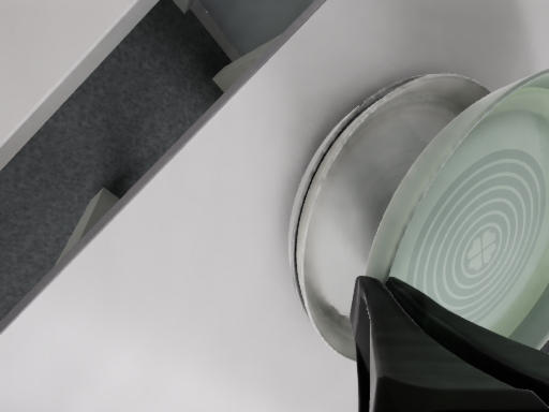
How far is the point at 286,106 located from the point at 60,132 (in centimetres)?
79.1

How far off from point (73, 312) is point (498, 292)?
240 millimetres

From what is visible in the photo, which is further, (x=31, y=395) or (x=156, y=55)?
(x=156, y=55)

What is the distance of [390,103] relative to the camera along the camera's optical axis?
164 mm

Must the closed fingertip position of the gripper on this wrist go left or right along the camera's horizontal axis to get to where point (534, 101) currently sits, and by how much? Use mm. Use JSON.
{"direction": "right", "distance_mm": 85}

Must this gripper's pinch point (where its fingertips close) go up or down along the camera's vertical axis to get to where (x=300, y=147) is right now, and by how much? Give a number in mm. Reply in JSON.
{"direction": "up", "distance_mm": 69}

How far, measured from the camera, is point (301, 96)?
0.157 metres

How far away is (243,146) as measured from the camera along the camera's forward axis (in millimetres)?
152

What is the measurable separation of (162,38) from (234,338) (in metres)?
0.820

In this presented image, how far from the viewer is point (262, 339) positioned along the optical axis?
0.626 feet

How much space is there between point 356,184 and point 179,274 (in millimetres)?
111

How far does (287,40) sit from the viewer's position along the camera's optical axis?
0.481 feet

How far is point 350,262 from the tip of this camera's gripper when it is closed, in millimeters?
68

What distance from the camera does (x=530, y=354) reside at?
64mm

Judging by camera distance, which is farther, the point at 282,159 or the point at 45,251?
the point at 45,251

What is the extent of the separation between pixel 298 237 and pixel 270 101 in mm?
72

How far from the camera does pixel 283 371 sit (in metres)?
0.207

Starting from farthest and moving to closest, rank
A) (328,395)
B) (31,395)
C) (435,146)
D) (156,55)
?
(156,55) > (328,395) > (31,395) > (435,146)

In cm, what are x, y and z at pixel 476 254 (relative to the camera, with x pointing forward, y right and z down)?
(16.2, 11.1, 2.7)

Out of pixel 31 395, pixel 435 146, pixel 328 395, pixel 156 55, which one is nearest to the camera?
pixel 435 146

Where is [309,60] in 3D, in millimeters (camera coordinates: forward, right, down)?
(154, 18, -76)

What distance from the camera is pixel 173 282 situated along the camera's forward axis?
155 millimetres

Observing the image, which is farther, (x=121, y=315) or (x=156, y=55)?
(x=156, y=55)

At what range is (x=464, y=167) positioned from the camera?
13.6 cm

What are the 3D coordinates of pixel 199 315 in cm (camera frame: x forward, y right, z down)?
(16.7, -4.3, 6.3)

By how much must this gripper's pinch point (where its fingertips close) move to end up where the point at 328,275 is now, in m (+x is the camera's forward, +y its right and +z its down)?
(0.062, -0.007, 0.006)

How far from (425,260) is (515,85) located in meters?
0.081
